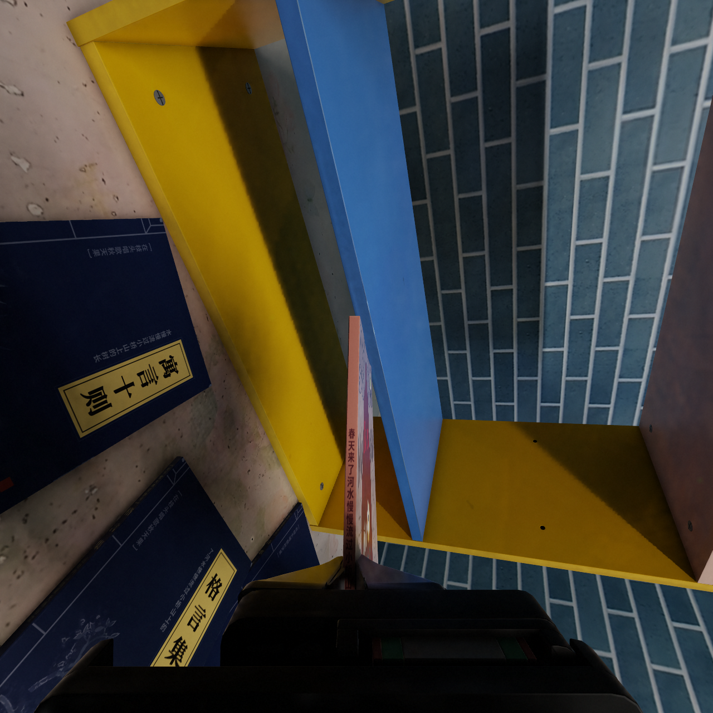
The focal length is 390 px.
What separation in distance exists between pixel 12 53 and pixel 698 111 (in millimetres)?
657

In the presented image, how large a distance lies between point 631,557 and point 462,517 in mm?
164

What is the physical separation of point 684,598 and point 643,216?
577 millimetres

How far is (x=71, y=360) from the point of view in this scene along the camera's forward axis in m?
0.220

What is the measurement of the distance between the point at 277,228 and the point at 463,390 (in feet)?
1.714

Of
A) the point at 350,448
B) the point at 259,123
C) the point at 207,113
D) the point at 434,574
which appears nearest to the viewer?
the point at 350,448

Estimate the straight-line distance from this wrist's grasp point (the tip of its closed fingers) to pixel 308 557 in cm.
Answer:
34.0

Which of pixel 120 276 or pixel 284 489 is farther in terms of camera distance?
pixel 284 489

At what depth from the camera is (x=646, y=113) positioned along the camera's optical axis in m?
0.483

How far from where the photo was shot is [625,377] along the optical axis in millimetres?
680

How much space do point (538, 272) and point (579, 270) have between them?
5.7 cm

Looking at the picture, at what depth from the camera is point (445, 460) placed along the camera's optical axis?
53.4 centimetres

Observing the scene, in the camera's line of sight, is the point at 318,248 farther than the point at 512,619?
Yes

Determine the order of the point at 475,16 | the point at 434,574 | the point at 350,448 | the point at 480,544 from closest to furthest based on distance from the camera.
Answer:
1. the point at 350,448
2. the point at 480,544
3. the point at 475,16
4. the point at 434,574

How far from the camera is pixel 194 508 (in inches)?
11.91

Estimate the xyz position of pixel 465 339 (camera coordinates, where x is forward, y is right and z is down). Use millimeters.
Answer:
(728, 201, -31)

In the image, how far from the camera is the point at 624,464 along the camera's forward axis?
18.49 inches

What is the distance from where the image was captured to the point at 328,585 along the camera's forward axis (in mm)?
96

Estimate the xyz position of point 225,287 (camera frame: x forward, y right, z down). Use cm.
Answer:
(33.9, -11.3, -5.9)

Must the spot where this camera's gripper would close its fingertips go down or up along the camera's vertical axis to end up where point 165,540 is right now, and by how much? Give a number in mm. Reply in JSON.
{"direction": "down", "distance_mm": 38}

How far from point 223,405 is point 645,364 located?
2.210 ft

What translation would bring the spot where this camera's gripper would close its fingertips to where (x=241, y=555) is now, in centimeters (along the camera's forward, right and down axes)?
(18.0, -9.8, 8.3)

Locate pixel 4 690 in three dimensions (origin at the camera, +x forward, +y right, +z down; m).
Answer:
(0.190, -0.170, 0.162)

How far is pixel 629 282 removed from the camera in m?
0.593

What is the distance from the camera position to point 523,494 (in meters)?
0.467

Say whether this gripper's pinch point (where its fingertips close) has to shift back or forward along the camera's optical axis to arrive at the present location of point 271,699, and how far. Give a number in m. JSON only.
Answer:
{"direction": "back", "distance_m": 0.099}

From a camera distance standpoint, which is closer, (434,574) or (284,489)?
(284,489)
